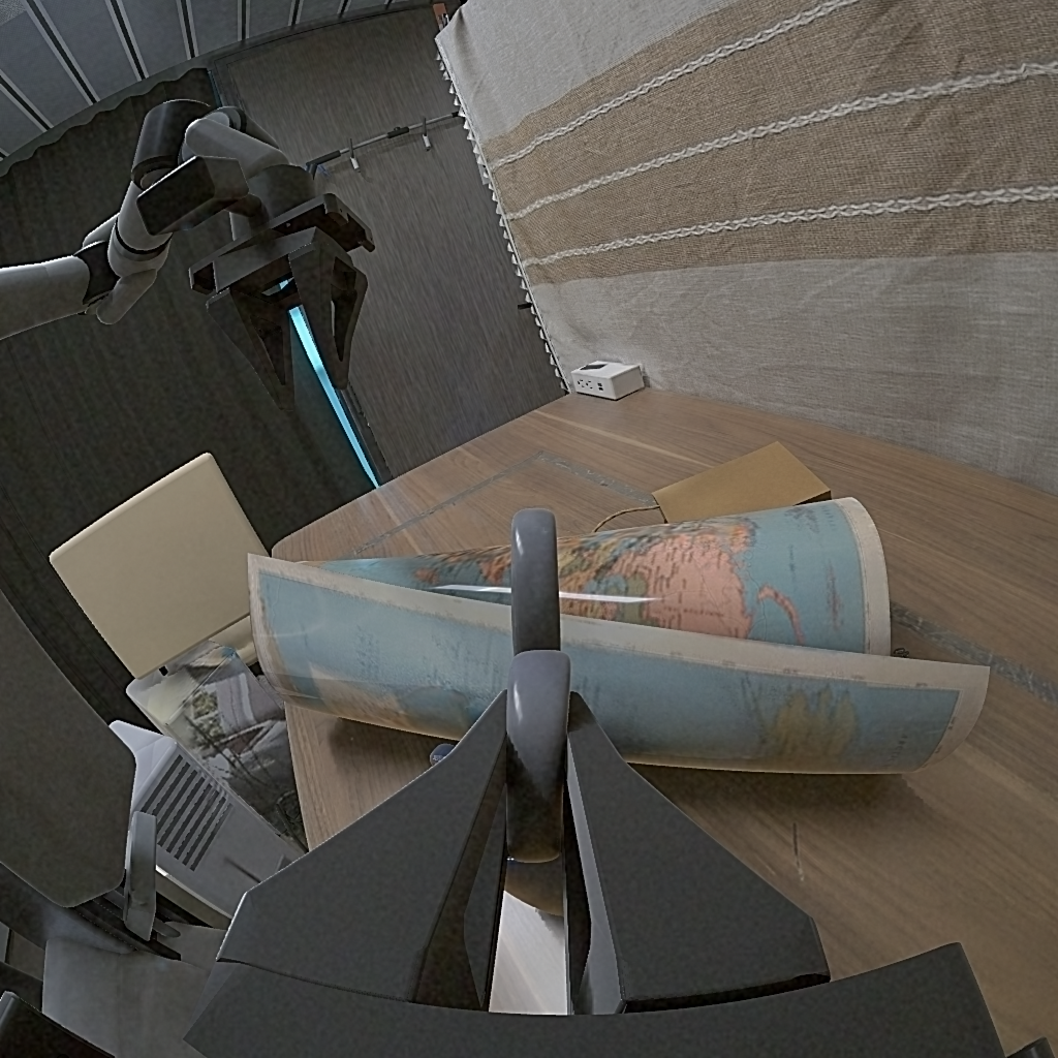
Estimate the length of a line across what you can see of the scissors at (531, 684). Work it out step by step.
Physical size ≈ 1.1 cm
Edge pixels: (507, 684), (570, 686)
Size in the image = √((570 − 507)² + (686 − 684)²) = 63 px
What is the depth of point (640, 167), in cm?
65.0
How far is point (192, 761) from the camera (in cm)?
94.8
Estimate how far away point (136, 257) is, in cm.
38.1
